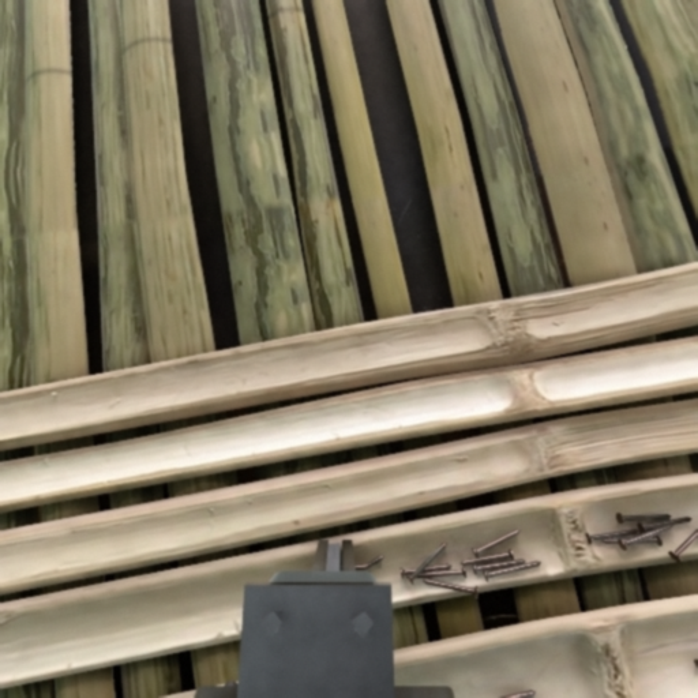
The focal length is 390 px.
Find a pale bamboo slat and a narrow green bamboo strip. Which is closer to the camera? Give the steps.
Pale bamboo slat: at (406, 544), depth ≈ 16.7 cm
Narrow green bamboo strip: at (382, 247), depth ≈ 20.4 cm
Comparison: 16.7 < 20.4
Answer: pale bamboo slat
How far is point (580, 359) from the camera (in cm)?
17.7
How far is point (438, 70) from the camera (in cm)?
22.3
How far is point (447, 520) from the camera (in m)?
0.167
